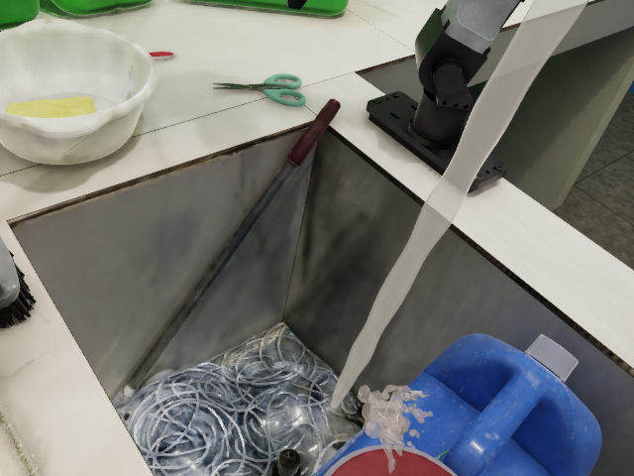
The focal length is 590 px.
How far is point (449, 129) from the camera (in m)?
0.721
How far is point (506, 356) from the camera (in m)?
0.506
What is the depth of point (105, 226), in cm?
65.7
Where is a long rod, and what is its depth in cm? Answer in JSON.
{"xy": [264, 199], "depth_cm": 78.3}
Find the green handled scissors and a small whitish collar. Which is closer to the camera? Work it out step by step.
Green handled scissors: pixel (298, 103), depth ≈ 79.4 cm
Small whitish collar: pixel (541, 349), depth ≈ 53.2 cm
Comparison: 53.2 < 79.4
Answer: small whitish collar
